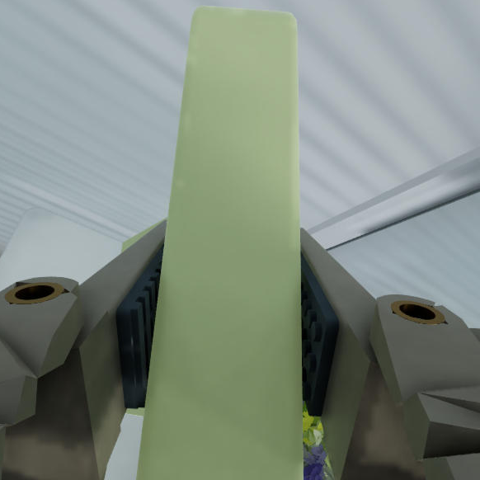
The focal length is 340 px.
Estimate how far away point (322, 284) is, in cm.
6.1
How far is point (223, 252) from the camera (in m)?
0.064
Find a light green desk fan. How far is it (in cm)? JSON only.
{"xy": [223, 433], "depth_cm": 5.4}
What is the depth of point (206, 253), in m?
0.064
